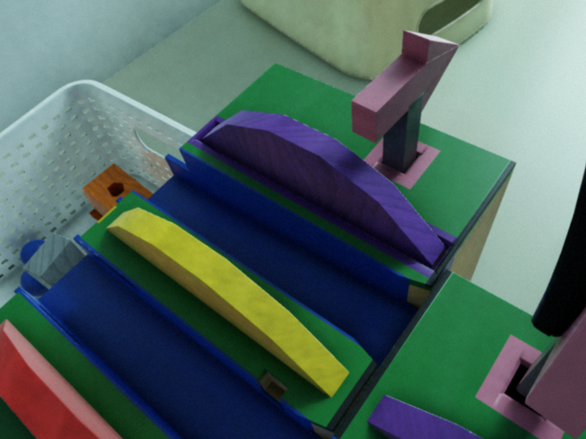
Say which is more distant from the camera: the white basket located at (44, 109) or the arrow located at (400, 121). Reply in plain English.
The more distant is the white basket.

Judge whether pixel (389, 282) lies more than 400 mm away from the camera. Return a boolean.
false

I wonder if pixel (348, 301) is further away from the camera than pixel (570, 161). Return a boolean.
false

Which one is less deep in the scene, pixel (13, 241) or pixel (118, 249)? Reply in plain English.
Pixel (118, 249), it seems.

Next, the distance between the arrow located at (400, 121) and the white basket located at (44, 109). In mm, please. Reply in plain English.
Around 250 mm, point to point.

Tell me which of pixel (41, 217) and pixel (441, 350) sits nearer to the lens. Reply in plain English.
Pixel (441, 350) is closer.

